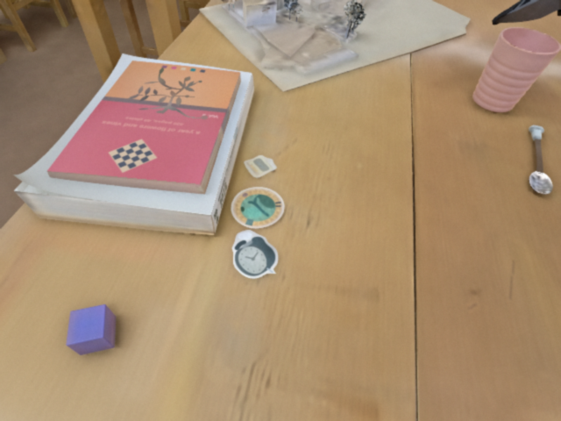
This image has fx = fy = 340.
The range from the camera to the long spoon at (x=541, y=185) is 449mm.
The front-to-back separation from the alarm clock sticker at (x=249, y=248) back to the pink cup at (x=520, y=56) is 103mm.
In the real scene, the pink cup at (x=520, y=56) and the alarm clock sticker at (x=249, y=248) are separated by 456mm, point to point.
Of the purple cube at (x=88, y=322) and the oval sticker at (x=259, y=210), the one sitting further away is the oval sticker.
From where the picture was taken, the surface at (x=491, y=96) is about 531mm away.
